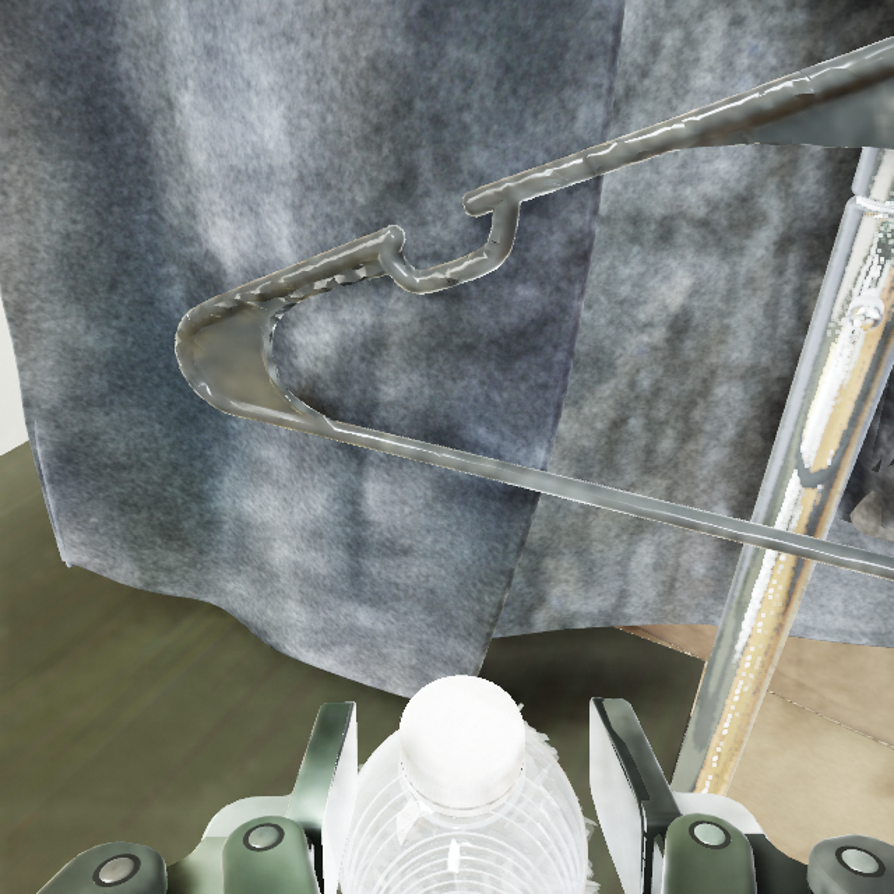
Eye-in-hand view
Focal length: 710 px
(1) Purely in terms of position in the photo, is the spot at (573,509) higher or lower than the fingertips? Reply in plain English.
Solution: In the photo, the spot at (573,509) appears higher than the fingertips.
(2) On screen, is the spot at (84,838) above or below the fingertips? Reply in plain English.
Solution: The spot at (84,838) appears below the fingertips in the photo.
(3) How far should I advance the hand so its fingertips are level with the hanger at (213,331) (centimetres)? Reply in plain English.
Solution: Along the gripper's pointing direction, the hanger at (213,331) lies ahead of the fingertips by 11.3 cm.
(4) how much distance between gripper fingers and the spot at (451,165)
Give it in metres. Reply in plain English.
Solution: Measured at the fingertips, my distance to the spot at (451,165) is 0.151 m.
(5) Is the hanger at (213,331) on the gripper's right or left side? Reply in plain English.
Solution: With the gripper as reference, the hanger at (213,331) sits to the left.
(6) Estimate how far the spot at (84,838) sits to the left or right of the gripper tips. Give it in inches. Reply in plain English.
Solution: Compared with the fingertips, the spot at (84,838) sits off to the side by 6.9 in to the left.
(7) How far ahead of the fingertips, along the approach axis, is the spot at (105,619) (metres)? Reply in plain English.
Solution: For the fingertips to be even with the spot at (105,619), the arm must advance 0.280 m.
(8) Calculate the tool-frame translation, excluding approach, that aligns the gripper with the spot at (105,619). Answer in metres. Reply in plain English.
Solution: In the end effector's frame, pointing the fingers straight at the spot at (105,619) calls for a shift of 0.218 m to the left and 0.094 m down.
